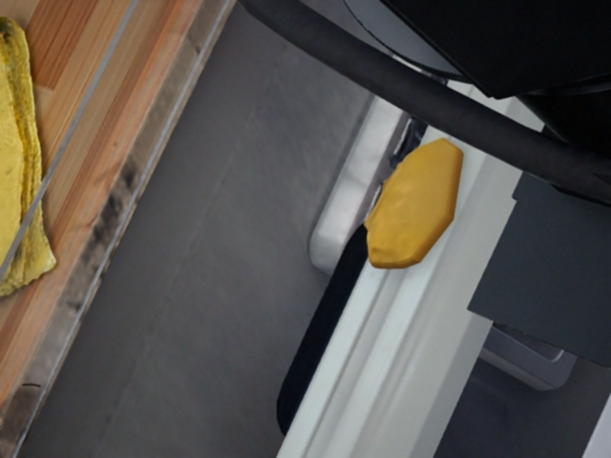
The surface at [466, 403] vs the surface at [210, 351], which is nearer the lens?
The surface at [210, 351] is nearer.
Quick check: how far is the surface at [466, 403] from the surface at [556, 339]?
Roughly 326mm.
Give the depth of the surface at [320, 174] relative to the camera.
About 505mm.
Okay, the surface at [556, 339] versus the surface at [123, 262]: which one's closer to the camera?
The surface at [556, 339] is the nearer one.
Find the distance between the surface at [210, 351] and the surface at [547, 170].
Estimated: 300mm.
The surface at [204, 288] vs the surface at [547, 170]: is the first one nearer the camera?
no
